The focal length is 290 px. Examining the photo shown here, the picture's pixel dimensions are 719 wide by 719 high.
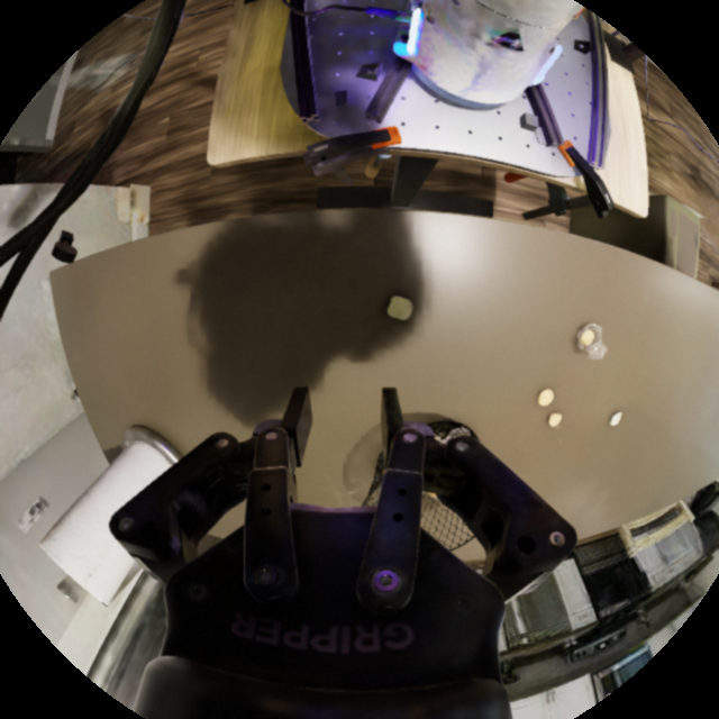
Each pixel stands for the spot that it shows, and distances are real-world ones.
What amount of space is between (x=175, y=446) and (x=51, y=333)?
0.926 m

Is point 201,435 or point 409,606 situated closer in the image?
point 409,606

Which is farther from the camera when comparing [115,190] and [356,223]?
[115,190]

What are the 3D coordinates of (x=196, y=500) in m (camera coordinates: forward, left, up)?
(0.078, 0.055, -0.047)

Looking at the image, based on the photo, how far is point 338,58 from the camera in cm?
22.2

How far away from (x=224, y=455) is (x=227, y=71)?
19.43 inches

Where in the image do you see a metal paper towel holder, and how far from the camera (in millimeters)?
(167,453), 405 millimeters

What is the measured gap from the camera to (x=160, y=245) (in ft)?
0.976

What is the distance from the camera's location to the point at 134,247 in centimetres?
29.9

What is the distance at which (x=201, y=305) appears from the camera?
32.5 cm

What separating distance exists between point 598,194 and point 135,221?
1699 mm

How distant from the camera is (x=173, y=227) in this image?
113.7 centimetres

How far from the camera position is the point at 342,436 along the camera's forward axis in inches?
14.99

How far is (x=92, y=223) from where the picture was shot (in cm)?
76.5

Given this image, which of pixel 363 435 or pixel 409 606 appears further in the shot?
pixel 363 435

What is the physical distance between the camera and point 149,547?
0.050 meters

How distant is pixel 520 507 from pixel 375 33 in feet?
1.599

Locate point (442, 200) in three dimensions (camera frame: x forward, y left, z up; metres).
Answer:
(0.925, -0.305, 0.587)
